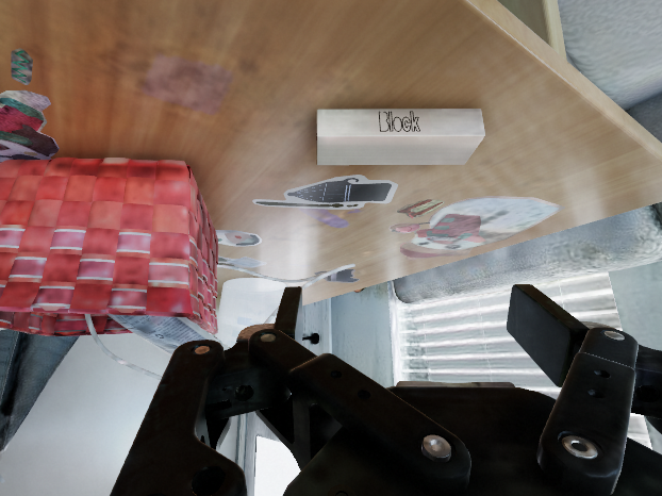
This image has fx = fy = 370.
Query: State the lateral offset of the red basket seen at [96, 225] with respect to the gripper tips.
1: left: 6.0 in
2: right: 6.0 in
Result: 1
Query: Give me the side offset to the white cable seen at [303, 280], measured from the fingertips.
1: right: 2.2 in
2: left: 2.2 in
Result: 2
Query: Based on the wrist camera, what up or down move of the end effector aligns it with the red basket seen at [96, 225]?
1: down: 0.9 in
2: up: 0.9 in
Result: 2
Query: Report the horizontal and vertical correction that brings the gripper in line with the block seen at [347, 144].
1: right: 0.9 in, then up: 2.5 in
2: left: 0.9 in, then up: 2.5 in
3: left: 0.9 in, then down: 2.5 in
4: right: 0.9 in, then down: 2.5 in
Result: 2
Query: Distance and direction, both horizontal and vertical, from the gripper's aim to the point at [33, 131]?
1: left: 7.1 in, then down: 2.7 in
2: right: 7.1 in, then down: 2.7 in
3: left: 7.1 in, then up: 2.7 in
4: right: 7.1 in, then up: 2.7 in
Result: 3
Query: What's the spacing between the jaw tips and the point at [565, 130]?
1: 4.7 in
2: 1.3 in
3: 2.4 in
Result: 1
Query: Lateral shift needed to align the end effector with the point at [254, 243]?
1: right: 3.8 in
2: left: 3.8 in
Result: 2
